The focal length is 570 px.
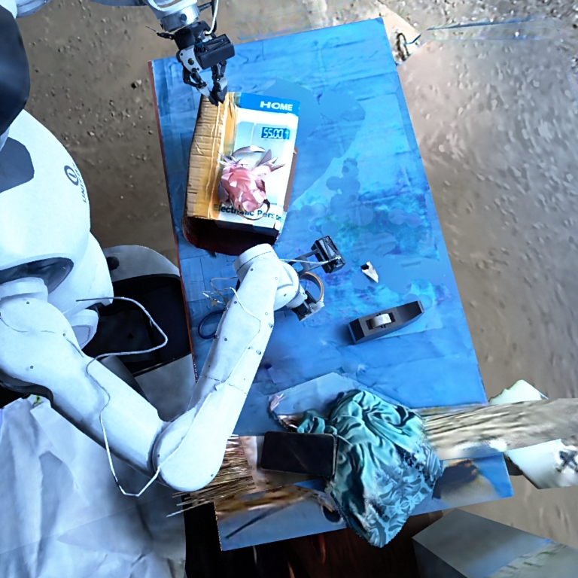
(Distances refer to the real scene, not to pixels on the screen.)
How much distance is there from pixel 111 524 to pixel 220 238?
732mm

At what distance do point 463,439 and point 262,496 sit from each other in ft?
1.41

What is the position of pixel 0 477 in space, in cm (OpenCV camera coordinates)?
(-71.4, 46.6, 142.1)

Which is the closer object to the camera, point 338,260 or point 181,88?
point 338,260

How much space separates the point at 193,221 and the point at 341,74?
1.773 feet

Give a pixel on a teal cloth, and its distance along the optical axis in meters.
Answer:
(406, 469), 1.146 meters

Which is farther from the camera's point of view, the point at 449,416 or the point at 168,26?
the point at 449,416

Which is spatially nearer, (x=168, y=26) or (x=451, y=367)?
(x=168, y=26)

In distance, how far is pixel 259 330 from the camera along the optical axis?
885 millimetres

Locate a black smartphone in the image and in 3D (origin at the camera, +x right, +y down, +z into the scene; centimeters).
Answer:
(295, 452), at (1.3, 33.1, 116.3)

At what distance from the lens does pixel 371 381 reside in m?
1.24

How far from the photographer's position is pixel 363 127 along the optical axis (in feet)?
4.63

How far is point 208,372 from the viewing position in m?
0.90

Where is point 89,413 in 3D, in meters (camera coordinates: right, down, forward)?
(-0.284, 0.177, 0.816)

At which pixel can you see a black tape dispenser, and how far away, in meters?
(372, 330), 1.222 meters

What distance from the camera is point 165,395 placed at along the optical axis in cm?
170.8

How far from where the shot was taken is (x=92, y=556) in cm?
135.6

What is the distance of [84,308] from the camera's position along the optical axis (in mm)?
1234

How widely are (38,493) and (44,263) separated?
2.656 ft

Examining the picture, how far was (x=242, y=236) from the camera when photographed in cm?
133.1
